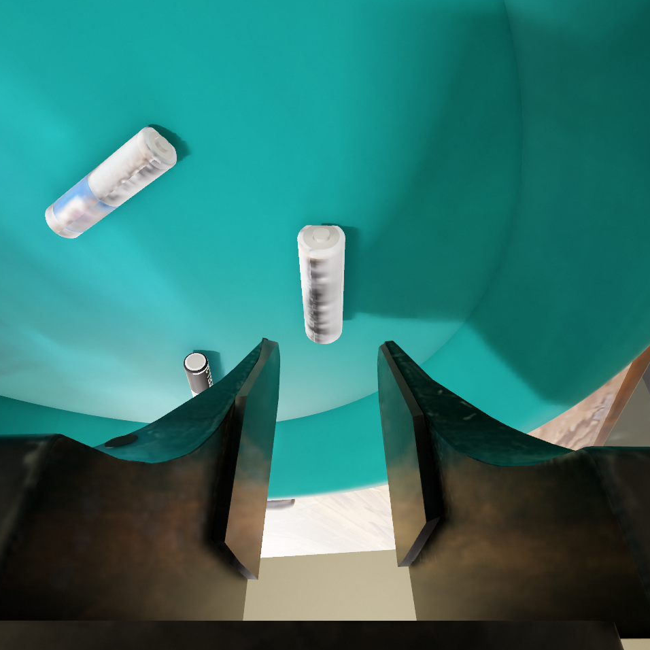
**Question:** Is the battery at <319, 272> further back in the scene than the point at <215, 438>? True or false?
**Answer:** true

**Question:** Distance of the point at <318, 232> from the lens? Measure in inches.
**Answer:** 5.2 in

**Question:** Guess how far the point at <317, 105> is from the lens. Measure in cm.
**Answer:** 10.5 cm

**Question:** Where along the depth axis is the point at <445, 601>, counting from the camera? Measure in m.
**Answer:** 0.080 m

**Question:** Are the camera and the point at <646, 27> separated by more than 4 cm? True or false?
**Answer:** true

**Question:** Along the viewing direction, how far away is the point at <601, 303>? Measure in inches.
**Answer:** 4.6 in

